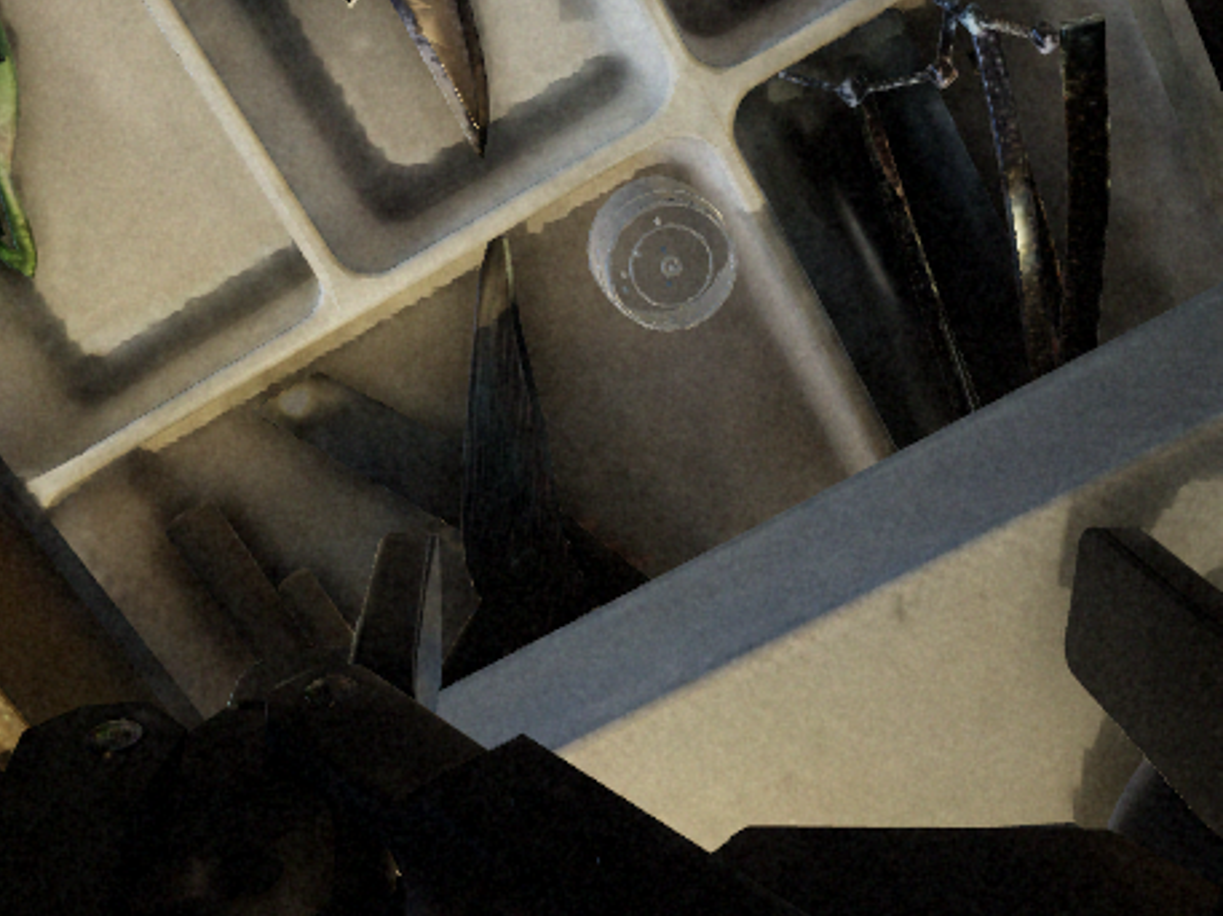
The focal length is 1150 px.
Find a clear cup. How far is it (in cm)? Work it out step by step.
Location: (683, 274)
Endpoints: (613, 303), (711, 205)
Span in pixels = sqrt((711 - 613)^2 + (303 - 205)^2) = 139 px
Physical span ≈ 3.3 cm
Distance = focal length * physical span / span in pixels = 1150 * 3.3 / 139 = 27.3 cm
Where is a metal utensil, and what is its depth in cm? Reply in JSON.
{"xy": [1085, 84], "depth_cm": 23.8}
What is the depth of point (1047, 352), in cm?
28.0
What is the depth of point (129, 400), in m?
0.295
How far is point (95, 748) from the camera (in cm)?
9.9
